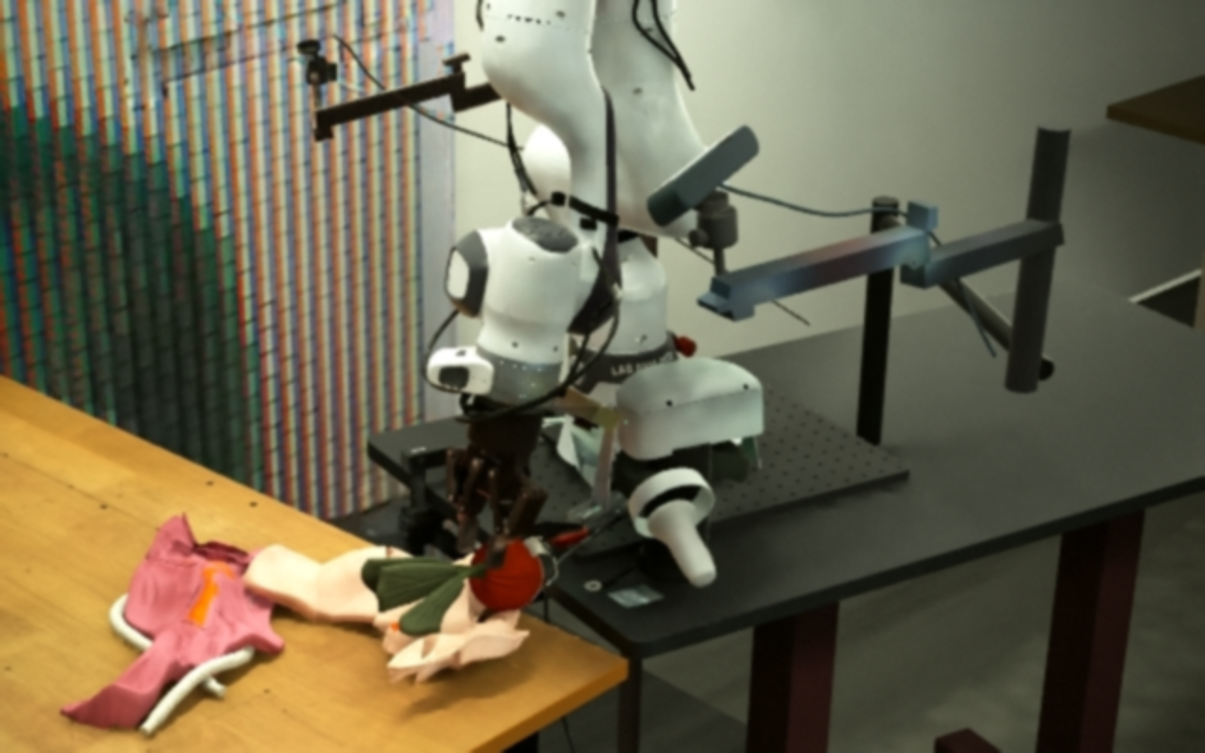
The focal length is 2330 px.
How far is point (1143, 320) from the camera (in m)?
3.328
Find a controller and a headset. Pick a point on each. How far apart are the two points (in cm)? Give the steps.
Controller: at (671, 522), depth ~ 246.0 cm
Headset: at (644, 424), depth ~ 247.0 cm
Gap across the image ~ 10.7 cm
Depth gap = 247.0 - 246.0 = 1.0 cm
Total distance = sqrt(gap across the image**2 + depth gap**2) = sqrt(10.7**2 + 1.0**2) = 10.7 cm
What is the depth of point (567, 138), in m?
2.395
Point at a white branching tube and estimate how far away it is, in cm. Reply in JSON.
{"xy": [232, 661], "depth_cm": 235.4}
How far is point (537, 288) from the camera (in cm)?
228.3
